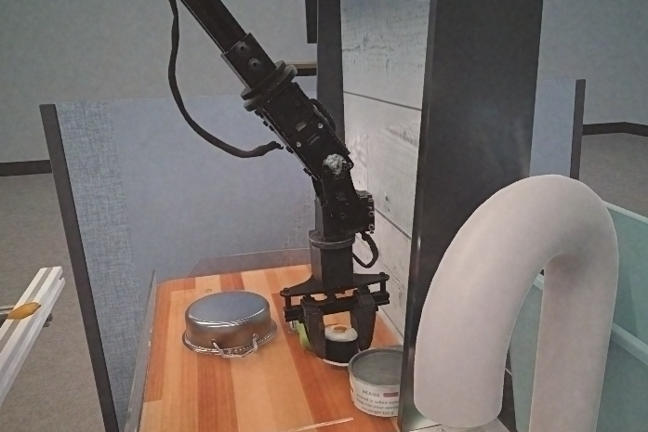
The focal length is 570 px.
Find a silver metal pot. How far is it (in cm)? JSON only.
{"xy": [211, 319], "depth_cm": 55.9}
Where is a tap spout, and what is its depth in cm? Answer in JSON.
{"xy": [552, 241], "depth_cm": 16.3}
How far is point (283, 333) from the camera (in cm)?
59.5
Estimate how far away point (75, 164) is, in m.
0.759
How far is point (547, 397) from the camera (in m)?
0.228
